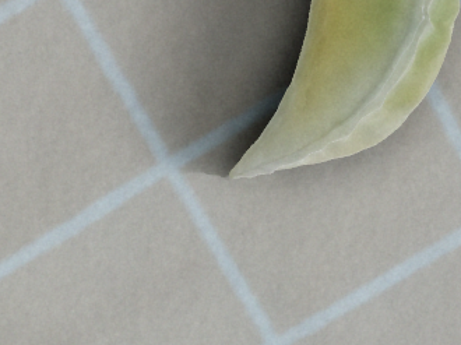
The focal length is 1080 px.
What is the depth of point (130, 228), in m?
0.196
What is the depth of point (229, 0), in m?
0.191
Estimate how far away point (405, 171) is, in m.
0.197
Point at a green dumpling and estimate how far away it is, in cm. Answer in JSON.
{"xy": [390, 53], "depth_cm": 16.5}
